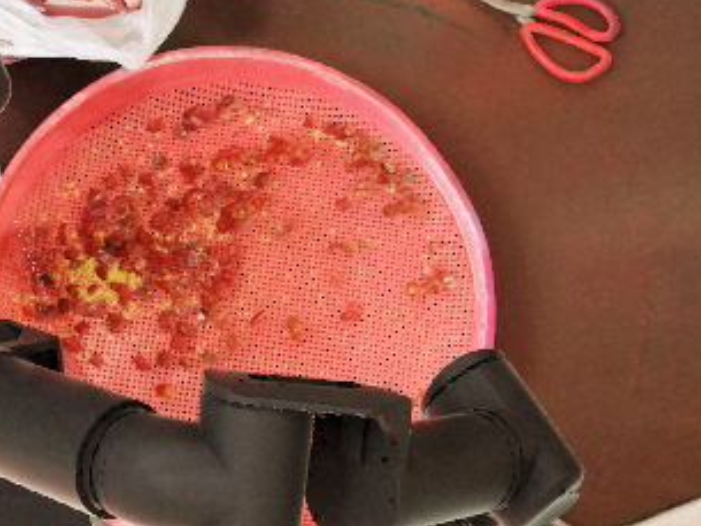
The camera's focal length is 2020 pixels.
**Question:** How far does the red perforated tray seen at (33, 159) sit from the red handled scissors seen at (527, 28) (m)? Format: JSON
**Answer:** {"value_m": 0.54}

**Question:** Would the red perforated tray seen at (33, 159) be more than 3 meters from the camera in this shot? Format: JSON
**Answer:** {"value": false}

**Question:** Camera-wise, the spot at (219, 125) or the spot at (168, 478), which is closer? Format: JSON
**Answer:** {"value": "spot at (168, 478)"}

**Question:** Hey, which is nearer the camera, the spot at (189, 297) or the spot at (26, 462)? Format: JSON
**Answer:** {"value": "spot at (26, 462)"}

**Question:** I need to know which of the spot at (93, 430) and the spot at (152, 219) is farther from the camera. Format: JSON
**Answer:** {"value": "spot at (152, 219)"}

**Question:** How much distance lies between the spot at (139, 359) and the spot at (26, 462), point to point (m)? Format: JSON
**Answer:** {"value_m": 0.60}

